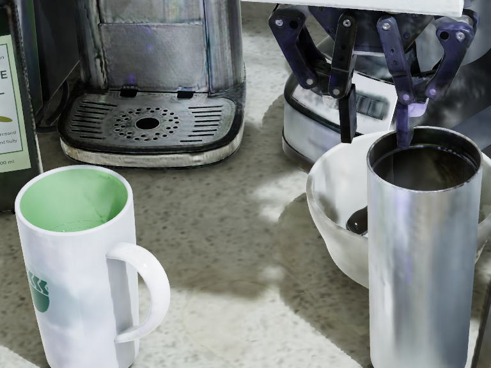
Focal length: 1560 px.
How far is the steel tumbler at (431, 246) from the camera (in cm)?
109.8
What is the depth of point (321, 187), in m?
1.271
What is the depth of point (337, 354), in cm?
119.8
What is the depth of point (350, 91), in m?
1.063
